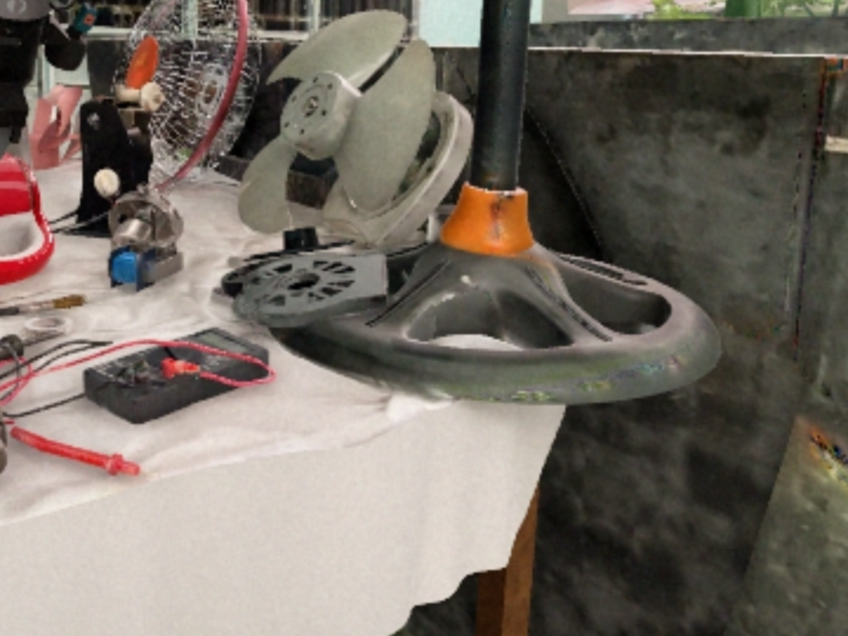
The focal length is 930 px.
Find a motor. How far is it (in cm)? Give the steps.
Location: (161, 257)
Endpoints: (110, 277), (162, 242)
Apparent size = sqrt((162 - 110)^2 + (277 - 242)^2) = 63 px
Real size: about 6.9 cm
Distance from the camera = focal length * real size / apparent size = 930 * 6.9 / 63 = 101.9 cm
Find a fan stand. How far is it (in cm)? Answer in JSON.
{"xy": [526, 305], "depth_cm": 81.3}
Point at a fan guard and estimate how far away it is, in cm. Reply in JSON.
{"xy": [144, 53], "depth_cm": 151.8}
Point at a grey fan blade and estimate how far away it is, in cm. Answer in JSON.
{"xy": [403, 95], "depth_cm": 116.3}
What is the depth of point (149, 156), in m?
1.242
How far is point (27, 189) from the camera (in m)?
1.045
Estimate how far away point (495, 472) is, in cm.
76.1
